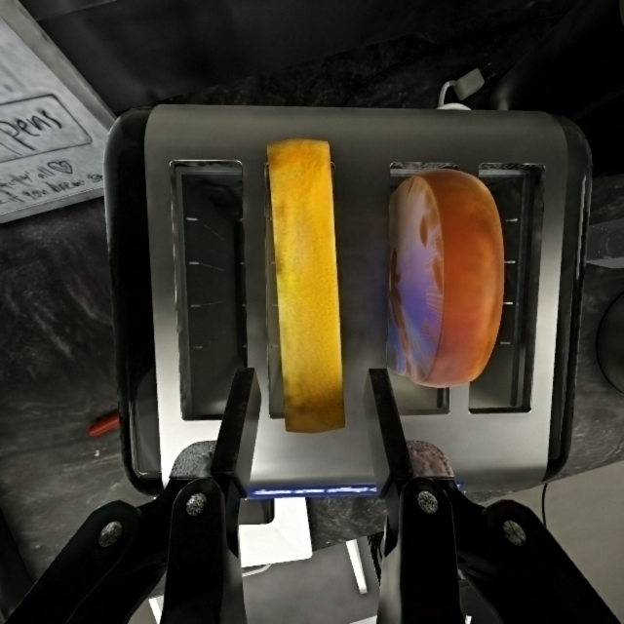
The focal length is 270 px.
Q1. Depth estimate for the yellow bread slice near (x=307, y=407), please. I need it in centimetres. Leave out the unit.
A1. 9.9

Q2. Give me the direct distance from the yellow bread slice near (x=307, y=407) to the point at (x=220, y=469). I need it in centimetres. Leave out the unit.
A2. 3.5

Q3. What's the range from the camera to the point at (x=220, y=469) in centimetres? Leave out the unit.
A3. 7.5

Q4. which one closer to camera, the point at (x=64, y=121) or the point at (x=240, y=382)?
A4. point at (x=240, y=382)

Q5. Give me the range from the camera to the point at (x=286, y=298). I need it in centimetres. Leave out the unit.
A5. 9.8

